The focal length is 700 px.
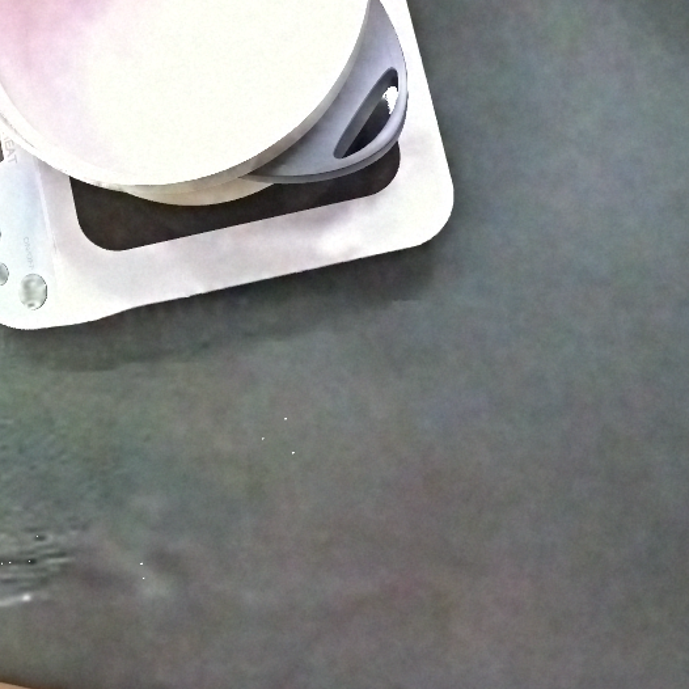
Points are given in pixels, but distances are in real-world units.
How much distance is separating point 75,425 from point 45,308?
2.05 inches

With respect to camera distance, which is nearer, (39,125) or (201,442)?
(39,125)

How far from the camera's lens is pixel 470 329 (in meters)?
0.26

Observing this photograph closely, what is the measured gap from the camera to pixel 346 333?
0.873 ft

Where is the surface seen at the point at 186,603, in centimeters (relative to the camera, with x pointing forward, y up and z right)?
(26.5, -9.4, -5.8)

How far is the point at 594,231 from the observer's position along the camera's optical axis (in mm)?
263

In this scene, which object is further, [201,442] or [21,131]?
[201,442]

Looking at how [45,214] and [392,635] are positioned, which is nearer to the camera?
[45,214]

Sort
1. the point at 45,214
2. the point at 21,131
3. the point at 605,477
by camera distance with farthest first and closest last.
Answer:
the point at 605,477 → the point at 45,214 → the point at 21,131

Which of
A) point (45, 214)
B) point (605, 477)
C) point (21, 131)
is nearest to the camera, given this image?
point (21, 131)

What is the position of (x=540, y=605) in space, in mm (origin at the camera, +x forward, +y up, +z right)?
(259, -92, 70)

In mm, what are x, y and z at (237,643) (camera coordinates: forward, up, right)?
(263, -107, -39)

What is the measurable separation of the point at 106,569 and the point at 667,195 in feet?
0.83

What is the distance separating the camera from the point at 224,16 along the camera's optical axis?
0.768ft

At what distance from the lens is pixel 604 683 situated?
256 mm

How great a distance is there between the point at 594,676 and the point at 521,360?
4.42 inches

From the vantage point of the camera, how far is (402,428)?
0.864ft

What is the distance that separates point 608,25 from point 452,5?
0.202 ft

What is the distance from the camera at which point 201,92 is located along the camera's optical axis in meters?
0.23

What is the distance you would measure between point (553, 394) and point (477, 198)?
7.9cm

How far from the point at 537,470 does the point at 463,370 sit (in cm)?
4.5

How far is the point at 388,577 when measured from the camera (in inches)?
10.30

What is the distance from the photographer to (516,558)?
26.0cm
